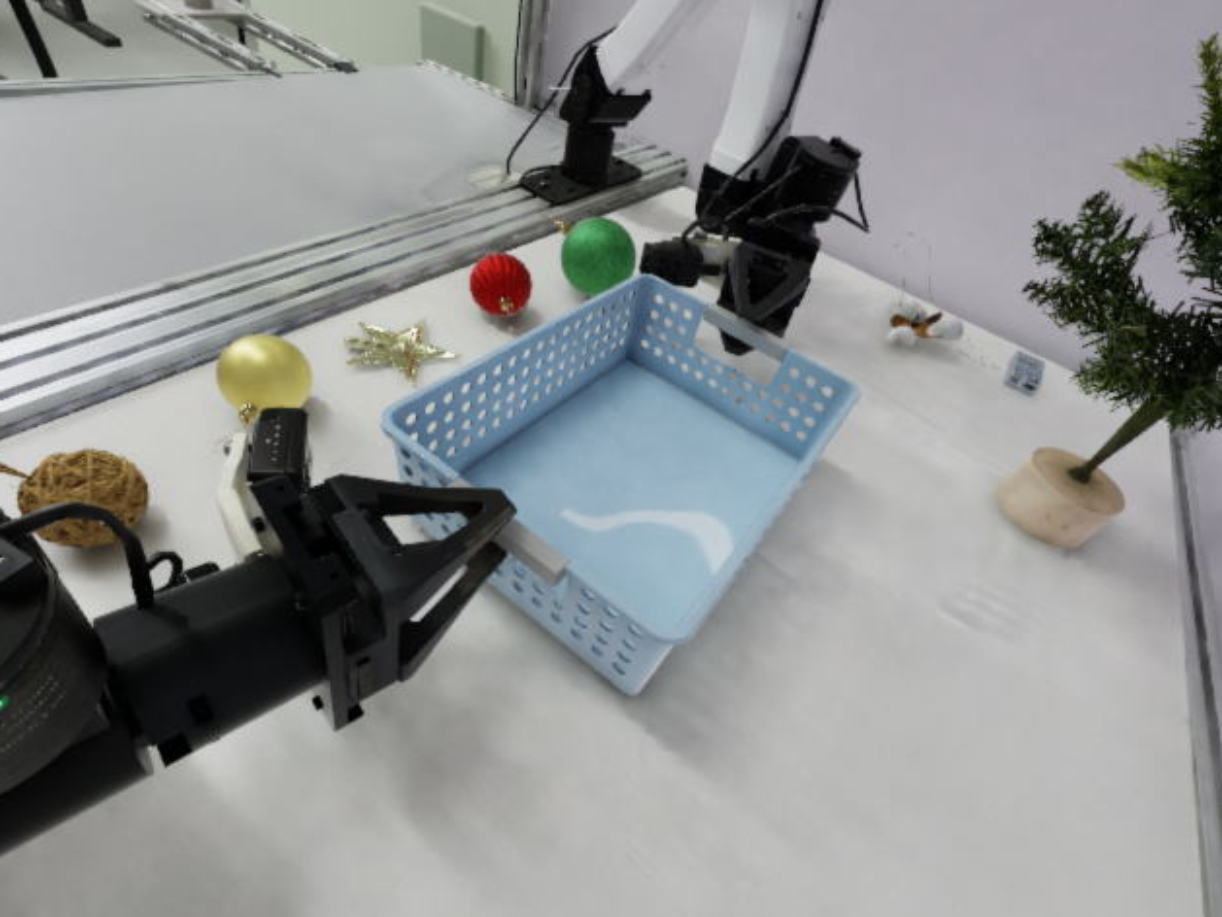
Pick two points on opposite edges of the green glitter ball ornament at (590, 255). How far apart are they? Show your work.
True span ≈ 7.5 cm
Edge pixels: (561, 260), (635, 249)
Span in the image = √((635 − 561)² + (260 − 249)²) = 75 px
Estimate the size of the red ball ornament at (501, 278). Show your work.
True span ≈ 5.7 cm
Edge pixels: (501, 252), (501, 316)
Span in the image = 316 − 252 = 64 px
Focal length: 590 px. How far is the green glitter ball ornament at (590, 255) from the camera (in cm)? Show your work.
Depth = focal length × true span / span in the image = 590 × 7.5 / 75 = 59.0 cm
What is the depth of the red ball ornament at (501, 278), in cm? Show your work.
Depth = focal length × true span / span in the image = 590 × 5.7 / 64 = 52.5 cm
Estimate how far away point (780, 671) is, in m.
0.366
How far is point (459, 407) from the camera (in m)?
0.384
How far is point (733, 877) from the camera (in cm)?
28.4
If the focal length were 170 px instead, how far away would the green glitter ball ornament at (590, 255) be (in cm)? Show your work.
Depth = focal length × true span / span in the image = 170 × 7.5 / 75 = 17.0 cm
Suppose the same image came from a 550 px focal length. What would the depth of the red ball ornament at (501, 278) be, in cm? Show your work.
Depth = focal length × true span / span in the image = 550 × 5.7 / 64 = 49.0 cm
